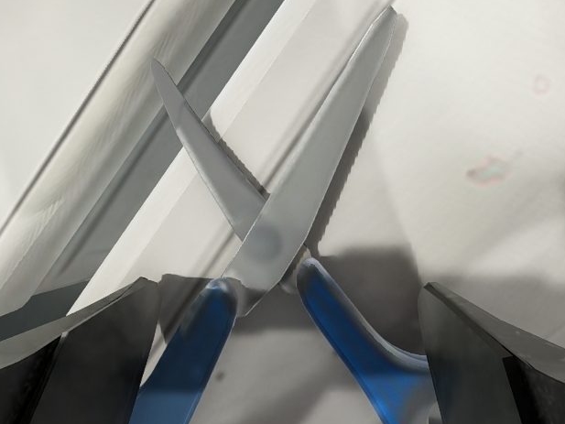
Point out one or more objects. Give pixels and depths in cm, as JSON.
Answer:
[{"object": "blue handled scissors", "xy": [245, 210], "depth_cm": 15.1}]

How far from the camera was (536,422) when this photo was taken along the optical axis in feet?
0.258

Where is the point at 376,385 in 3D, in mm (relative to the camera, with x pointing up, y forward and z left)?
(-54, 141, -29)

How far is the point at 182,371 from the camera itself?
0.460ft

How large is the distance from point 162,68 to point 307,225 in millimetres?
73

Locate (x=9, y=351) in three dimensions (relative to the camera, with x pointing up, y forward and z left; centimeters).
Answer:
(-2.7, 8.9, 5.4)

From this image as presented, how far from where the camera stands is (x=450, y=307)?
0.377ft

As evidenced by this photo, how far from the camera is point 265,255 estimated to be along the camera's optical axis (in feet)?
0.480

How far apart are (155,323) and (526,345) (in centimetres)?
10.8

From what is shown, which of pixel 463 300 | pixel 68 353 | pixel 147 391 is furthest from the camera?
pixel 147 391

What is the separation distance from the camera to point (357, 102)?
0.479ft

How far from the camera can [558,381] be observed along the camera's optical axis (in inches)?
2.82

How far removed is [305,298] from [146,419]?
62 millimetres

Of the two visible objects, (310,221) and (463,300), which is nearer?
(463,300)

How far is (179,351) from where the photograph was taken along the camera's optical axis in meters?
0.140

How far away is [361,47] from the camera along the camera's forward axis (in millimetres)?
146

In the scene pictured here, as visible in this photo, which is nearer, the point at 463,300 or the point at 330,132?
the point at 463,300

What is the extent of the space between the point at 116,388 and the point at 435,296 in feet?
0.296
